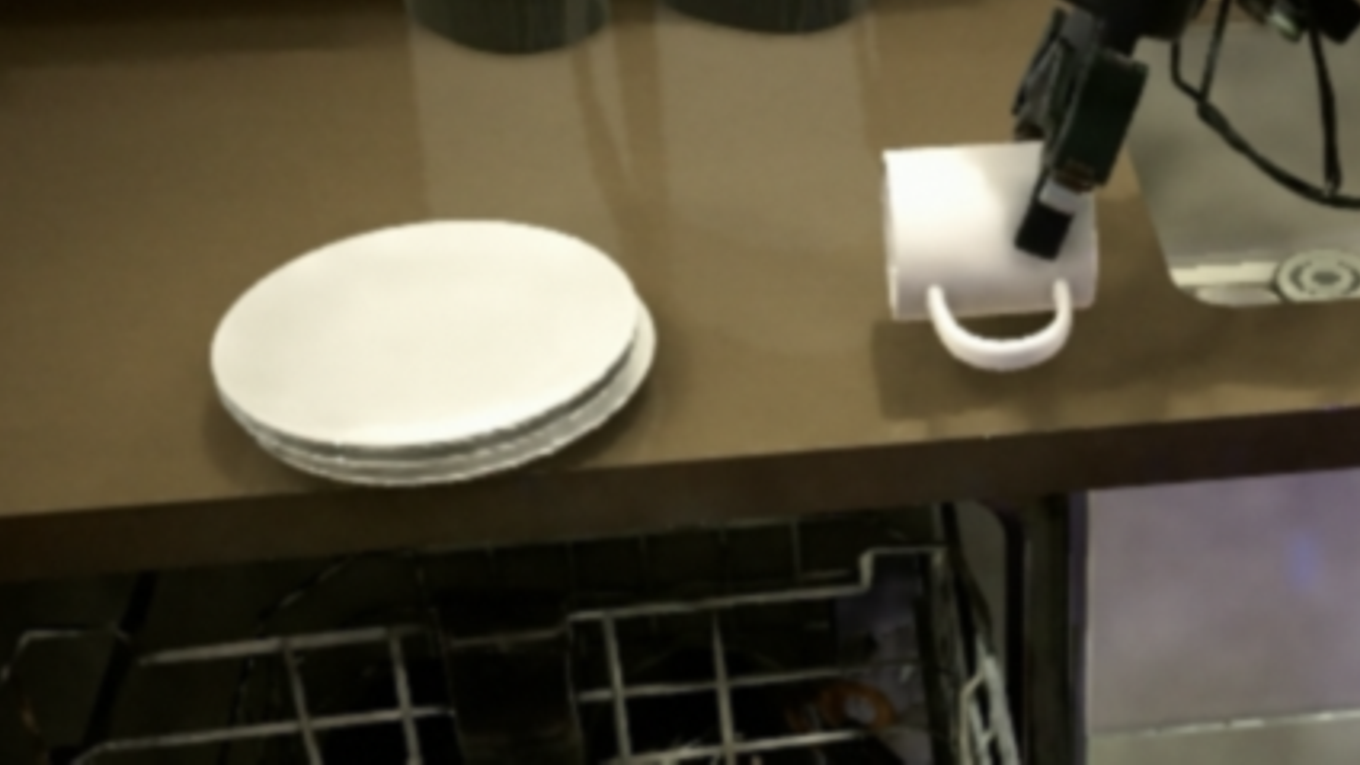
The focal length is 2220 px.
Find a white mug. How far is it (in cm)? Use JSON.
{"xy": [955, 260], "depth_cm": 103.8}
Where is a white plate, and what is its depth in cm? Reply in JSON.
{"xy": [404, 347], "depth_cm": 108.4}
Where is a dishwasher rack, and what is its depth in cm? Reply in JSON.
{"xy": [510, 673], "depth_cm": 120.5}
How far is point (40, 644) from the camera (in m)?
1.289
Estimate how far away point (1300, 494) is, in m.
1.125
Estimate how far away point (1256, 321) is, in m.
1.153
